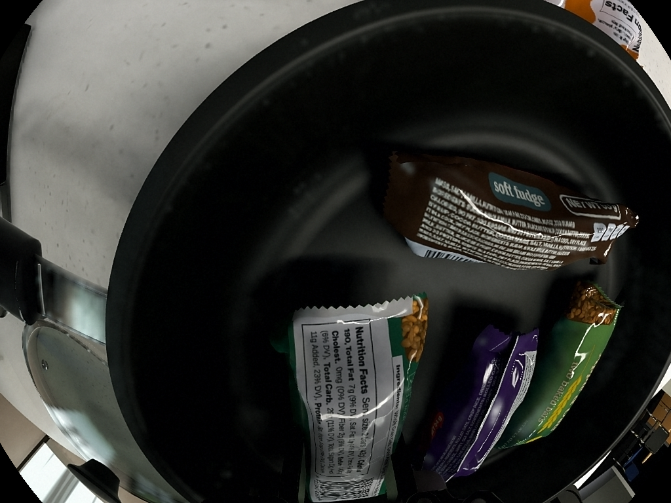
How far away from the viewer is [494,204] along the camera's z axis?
0.066 m

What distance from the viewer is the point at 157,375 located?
6.2cm

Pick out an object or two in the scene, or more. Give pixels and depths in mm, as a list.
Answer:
- purple wrapped snack bar (500, 366): 88 mm
- green snack bar (566, 377): 88 mm
- dark brown wrapped snack bar (532, 213): 68 mm

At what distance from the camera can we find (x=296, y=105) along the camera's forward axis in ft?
0.143

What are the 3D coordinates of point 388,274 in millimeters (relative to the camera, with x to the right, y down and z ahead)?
(21, 9, 101)

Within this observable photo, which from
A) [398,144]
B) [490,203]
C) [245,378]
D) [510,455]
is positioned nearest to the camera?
[490,203]

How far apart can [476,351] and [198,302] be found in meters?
0.104

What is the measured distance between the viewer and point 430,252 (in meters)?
0.089

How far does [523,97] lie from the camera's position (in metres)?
0.069

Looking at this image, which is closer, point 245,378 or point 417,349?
point 417,349

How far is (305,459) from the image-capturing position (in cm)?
8.8

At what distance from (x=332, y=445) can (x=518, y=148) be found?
134 mm

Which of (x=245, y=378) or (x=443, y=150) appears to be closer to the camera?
(x=443, y=150)

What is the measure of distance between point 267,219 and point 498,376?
110 millimetres

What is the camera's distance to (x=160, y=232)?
0.136 feet

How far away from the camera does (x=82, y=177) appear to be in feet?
0.309

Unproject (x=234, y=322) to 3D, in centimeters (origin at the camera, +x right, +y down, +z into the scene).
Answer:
(-4.2, 3.0, 10.3)

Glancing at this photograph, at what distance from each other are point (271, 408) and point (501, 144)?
0.164m
